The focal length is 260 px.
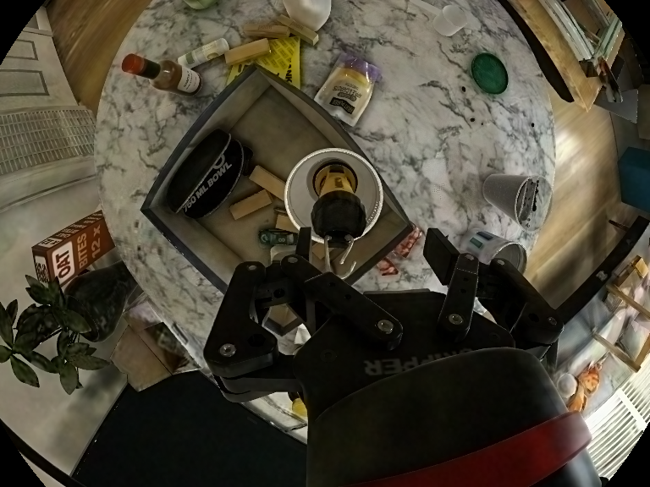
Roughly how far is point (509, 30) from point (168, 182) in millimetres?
708

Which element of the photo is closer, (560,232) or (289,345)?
(289,345)

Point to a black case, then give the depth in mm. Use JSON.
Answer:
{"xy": [205, 192], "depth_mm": 398}

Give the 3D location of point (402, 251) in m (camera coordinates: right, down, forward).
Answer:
(0.144, 0.015, 0.459)

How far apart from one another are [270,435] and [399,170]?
104.5cm

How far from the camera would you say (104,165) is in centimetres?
39.8

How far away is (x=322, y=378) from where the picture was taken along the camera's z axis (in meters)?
0.07

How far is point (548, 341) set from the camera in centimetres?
7.1

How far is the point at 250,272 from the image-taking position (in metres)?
0.11

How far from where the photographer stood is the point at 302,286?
0.10 m

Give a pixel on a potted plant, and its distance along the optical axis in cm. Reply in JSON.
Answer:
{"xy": [112, 286], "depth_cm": 50.0}

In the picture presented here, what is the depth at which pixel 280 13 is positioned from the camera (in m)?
0.31

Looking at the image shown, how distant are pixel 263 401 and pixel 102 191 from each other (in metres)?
0.90

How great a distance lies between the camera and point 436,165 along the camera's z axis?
0.41 meters

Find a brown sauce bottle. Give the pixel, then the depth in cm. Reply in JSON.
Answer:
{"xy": [177, 84], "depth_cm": 28.7}

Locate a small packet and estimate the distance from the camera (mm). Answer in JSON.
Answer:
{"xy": [346, 79], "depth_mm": 334}

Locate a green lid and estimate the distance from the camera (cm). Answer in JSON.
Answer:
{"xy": [489, 80], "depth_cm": 33.8}

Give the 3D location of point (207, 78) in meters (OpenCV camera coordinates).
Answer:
(-0.206, -0.290, 0.350)

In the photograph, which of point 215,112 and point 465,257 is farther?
point 215,112

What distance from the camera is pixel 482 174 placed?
41.0 cm

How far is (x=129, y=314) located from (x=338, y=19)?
84.2cm

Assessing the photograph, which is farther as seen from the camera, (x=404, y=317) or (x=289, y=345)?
(x=289, y=345)
